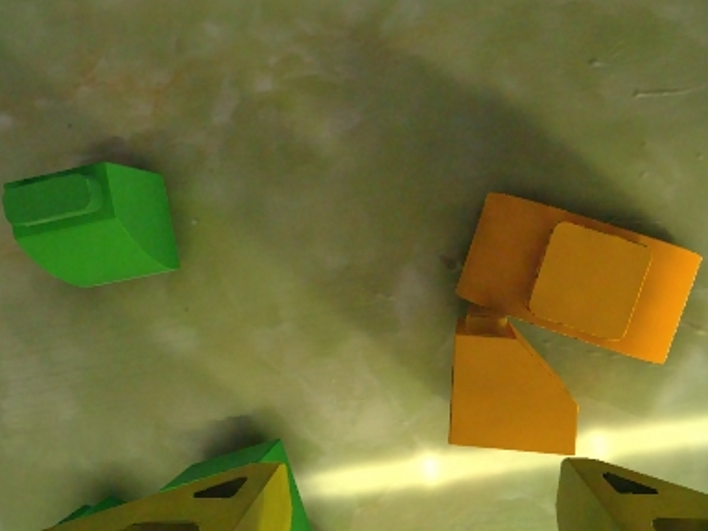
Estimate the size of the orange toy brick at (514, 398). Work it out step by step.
Physical size ≈ 3.1 cm
Edges: (511, 449), (518, 332)
Apparent size = √((518 - 511)² + (449 - 332)²) = 117 px
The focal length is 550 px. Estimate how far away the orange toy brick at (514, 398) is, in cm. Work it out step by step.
Distance = focal length · physical size / apparent size = 550 · 3.1 / 117 = 14.6 cm
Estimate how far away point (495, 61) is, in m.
0.169
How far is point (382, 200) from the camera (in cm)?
17.4
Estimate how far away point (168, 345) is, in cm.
18.4
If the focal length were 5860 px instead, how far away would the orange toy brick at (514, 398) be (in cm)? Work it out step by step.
Distance = focal length · physical size / apparent size = 5860 · 3.1 / 117 = 155.3 cm
